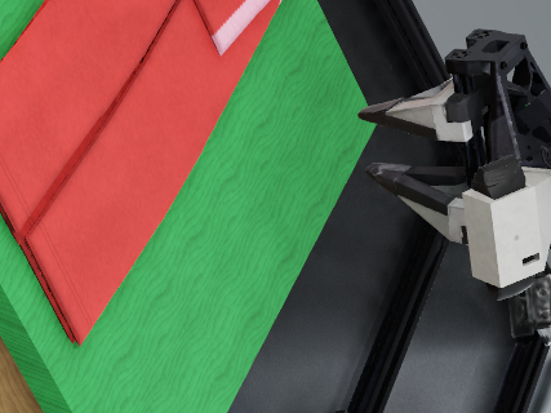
Question: How far would I have to move to get from the surface at column 394, row 39 to the surface at column 359, row 362 in a straight line? Answer in m. Just the number.
Answer: 0.3

Question: Along the viewing direction, how far away is the surface at column 440, row 211? Answer in m. Just the number.
Answer: 2.2

Question: Please estimate how far the surface at column 338, row 282 lies from the surface at column 74, row 389. Answer in m. Just the number.
Answer: 0.5

Question: What depth does the camera see the surface at column 250, row 399 at? Answer in m. Just the number.
Answer: 2.5

Question: What is the depth value of the surface at column 318, row 216? Answer in m. Just the number.
Answer: 2.4

Question: the camera and the surface at column 74, row 389 less than 1.6 metres apart? Return a boolean.
Answer: False

Question: Depth reading at the surface at column 359, row 362? Answer in m. Just the number.
Answer: 2.6

Question: Give me the range from the camera to the surface at column 338, row 282. Answer in m. Just the number.
Answer: 2.6

